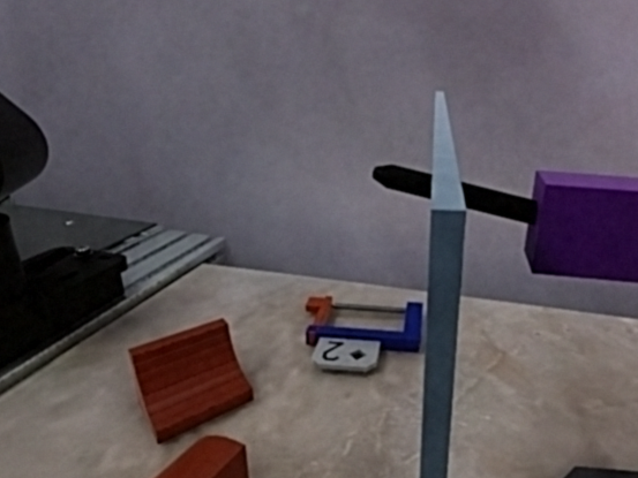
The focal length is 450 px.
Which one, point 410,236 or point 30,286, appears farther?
point 410,236

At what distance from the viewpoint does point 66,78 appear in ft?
1.809

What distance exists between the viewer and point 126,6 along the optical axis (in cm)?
49.2

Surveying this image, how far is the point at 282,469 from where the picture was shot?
0.816 ft

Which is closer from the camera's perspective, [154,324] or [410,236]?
[154,324]

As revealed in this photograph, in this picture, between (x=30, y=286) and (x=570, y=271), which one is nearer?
(x=570, y=271)

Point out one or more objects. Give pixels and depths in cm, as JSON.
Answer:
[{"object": "hollow moulding", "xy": [203, 366], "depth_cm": 30.1}]

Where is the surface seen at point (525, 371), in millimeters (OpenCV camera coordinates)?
(152, 96, 296)

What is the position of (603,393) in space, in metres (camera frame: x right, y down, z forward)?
(0.196, 0.106, 0.268)

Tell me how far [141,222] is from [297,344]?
31.0cm

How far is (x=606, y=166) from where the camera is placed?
360mm

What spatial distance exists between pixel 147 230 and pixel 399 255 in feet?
0.952

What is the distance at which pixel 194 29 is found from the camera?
0.472 metres

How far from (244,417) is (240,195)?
284mm

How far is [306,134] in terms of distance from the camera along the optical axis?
1.529 ft

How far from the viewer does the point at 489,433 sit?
9.86 inches

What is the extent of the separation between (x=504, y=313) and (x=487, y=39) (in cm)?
24.5

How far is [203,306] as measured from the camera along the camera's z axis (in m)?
0.416
